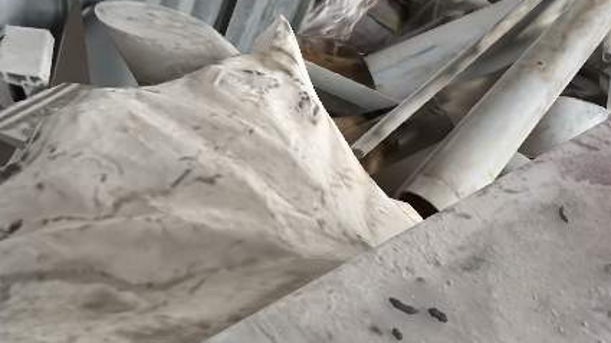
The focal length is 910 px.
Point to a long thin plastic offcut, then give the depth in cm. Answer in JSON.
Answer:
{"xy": [442, 79], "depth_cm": 143.8}

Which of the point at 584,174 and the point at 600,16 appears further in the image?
the point at 600,16

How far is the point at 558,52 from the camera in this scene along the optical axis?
4.974ft

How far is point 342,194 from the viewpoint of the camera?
838 mm

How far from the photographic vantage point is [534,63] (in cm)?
149.4

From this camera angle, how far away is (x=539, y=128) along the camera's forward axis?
1.602 metres

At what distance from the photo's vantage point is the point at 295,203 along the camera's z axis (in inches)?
30.73

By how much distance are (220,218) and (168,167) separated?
7.0 centimetres

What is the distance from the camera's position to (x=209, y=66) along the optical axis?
2.928ft

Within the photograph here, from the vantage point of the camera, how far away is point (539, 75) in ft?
4.853

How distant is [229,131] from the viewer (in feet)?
2.660

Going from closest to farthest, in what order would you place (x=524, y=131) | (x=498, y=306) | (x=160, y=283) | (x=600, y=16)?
(x=498, y=306)
(x=160, y=283)
(x=524, y=131)
(x=600, y=16)

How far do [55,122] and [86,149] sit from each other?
0.171 ft

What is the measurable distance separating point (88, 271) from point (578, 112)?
3.645ft

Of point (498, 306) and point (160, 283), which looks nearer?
point (498, 306)

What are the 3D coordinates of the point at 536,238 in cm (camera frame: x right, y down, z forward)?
(17.5, 5.1, 68.8)

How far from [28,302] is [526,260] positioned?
37.6 cm

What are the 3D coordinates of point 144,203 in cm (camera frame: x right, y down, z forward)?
(-13.2, 2.6, 75.8)
